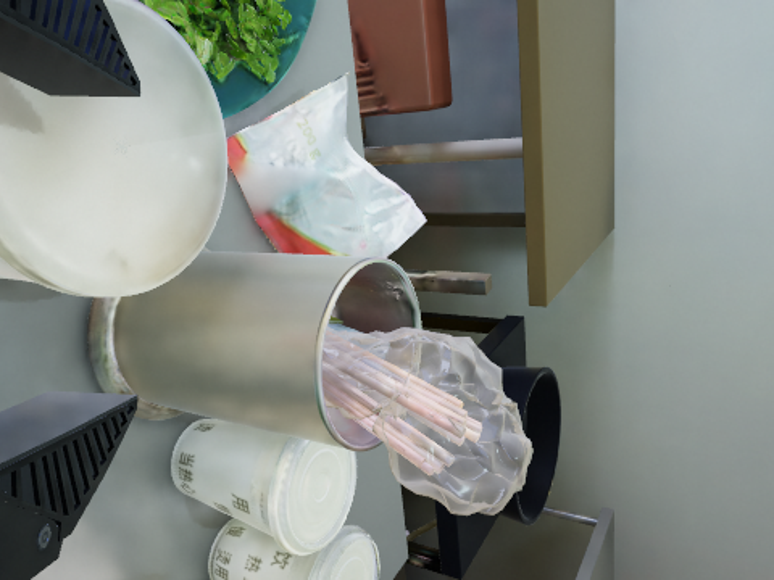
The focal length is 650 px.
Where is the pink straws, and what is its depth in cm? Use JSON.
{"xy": [447, 458], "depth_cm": 28.6}
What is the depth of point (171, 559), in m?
0.434
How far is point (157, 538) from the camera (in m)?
0.422
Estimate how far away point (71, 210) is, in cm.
24.2
